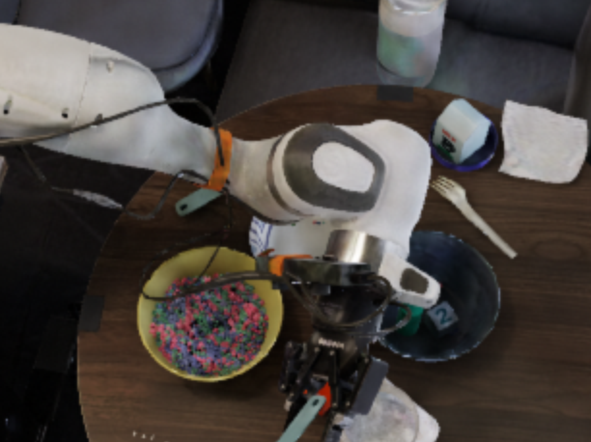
Prompt: Does the off-white sheet at pixel (559,161) measure less than 0.17 m from side to side? Answer yes or no.
Response: yes

Prompt: What depth would a depth sensor at the camera report for the off-white sheet at pixel (559,161)? (in metres)
Response: 1.37 m

